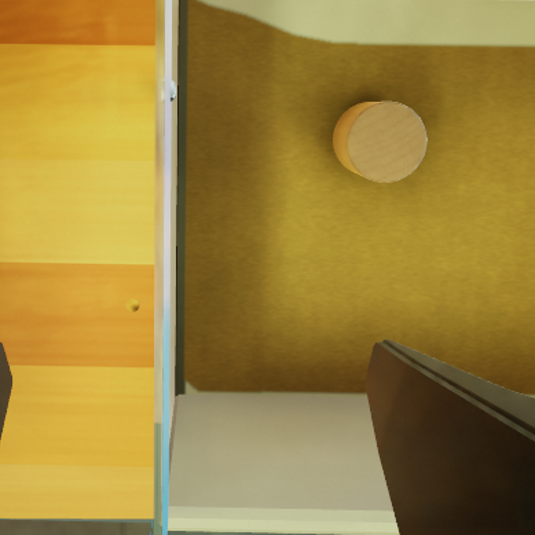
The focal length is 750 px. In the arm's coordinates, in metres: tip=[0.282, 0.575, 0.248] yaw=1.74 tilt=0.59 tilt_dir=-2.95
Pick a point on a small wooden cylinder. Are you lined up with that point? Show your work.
Small wooden cylinder: at (398, 134)
Spot straight below the gripper: (201, 213)
Error right in the picture: about 0.070 m
Error up in the picture: about 0.034 m
Picture right, in the arm's axes = (cos(yaw), sin(yaw)) = (cos(1.74), sin(1.74)) = (-0.168, 0.986)
Picture up, in the arm's axes = (-sin(yaw), cos(yaw)) = (-0.986, -0.168)
Move = error right * picture right + error up * picture up = 0.070 * (-0.168, 0.986) + 0.034 * (-0.986, -0.168) = (-0.045, 0.063) m
Target = tip + move = (0.282, 0.575) + (-0.045, 0.063) = (0.237, 0.638) m
Length of the move = sqrt((-0.045)^2 + 0.063^2) = 0.077 m
Lined up (within 0.02 m)? 0.077 >= 0.02, so no
